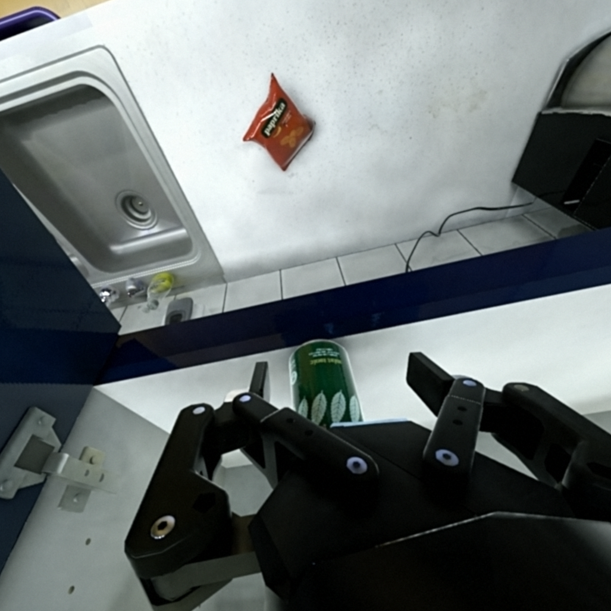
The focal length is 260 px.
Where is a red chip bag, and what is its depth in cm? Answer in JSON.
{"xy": [279, 134], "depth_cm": 58.5}
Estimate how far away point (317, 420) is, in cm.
18.7
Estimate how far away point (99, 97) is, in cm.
64.4
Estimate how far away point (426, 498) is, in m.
0.07
